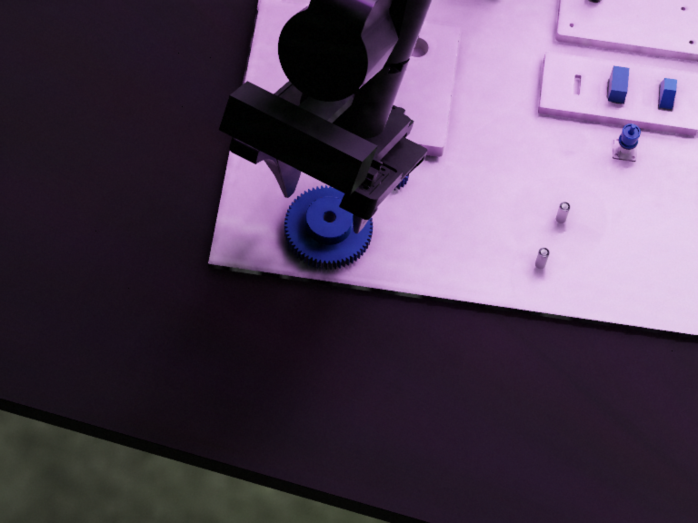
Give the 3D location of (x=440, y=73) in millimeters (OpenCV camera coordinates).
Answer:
(67, -138, 1434)

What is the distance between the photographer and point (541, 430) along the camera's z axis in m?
1.33

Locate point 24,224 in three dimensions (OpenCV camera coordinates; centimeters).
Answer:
(-22.9, -2.6, 138.3)

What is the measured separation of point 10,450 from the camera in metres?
2.11

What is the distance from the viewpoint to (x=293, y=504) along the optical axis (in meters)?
2.10

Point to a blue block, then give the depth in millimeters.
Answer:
(619, 87), 1423 millimeters

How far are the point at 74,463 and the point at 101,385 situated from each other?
799 millimetres

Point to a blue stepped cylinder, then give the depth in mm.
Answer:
(627,139), 1404 mm

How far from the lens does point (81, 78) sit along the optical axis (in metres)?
1.44

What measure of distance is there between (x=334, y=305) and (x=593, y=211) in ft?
0.66

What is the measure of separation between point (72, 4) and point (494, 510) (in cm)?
49.7

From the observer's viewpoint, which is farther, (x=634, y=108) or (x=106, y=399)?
(x=634, y=108)

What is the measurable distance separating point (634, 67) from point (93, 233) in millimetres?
416

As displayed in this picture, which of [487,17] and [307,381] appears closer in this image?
[307,381]

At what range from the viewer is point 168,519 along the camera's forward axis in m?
2.09

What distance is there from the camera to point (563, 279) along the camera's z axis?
137.9 cm

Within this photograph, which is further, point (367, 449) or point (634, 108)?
point (634, 108)

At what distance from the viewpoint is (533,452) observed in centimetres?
132.5

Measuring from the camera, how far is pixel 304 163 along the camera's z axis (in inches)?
46.05
